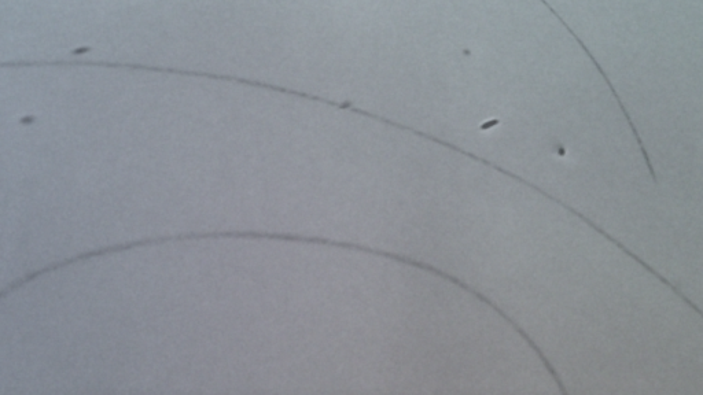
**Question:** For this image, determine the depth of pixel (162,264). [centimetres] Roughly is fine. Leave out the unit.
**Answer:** 20

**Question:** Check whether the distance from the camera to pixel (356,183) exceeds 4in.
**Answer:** yes

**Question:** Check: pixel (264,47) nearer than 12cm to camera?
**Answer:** no

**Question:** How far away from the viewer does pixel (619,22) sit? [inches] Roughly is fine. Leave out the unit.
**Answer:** 10

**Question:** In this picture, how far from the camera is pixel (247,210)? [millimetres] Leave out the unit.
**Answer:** 210

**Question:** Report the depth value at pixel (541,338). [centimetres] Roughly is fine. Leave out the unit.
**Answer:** 20

